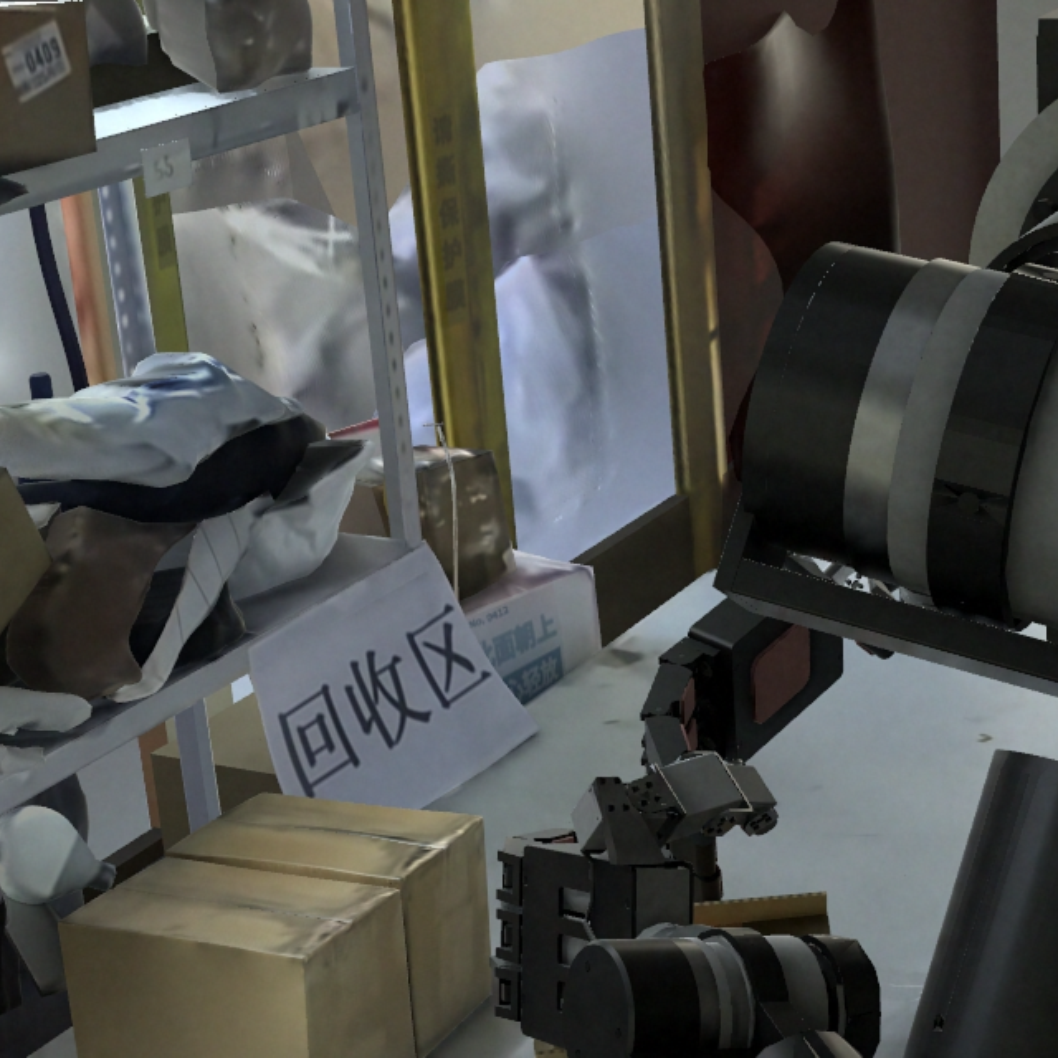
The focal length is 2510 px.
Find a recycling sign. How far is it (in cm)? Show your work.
Position in the image: (407, 680)
Edges: (329, 626), (436, 800)
Size in the image = sqrt((436 - 329)^2 + (800 - 626)^2) = 204 px
Real size: about 18.0 cm
Depth = focal length * real size / size in the image = 2510 * 18.0 / 204 = 221.5 cm
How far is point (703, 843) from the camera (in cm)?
158.1
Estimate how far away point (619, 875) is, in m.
1.313
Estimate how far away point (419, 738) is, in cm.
221.6
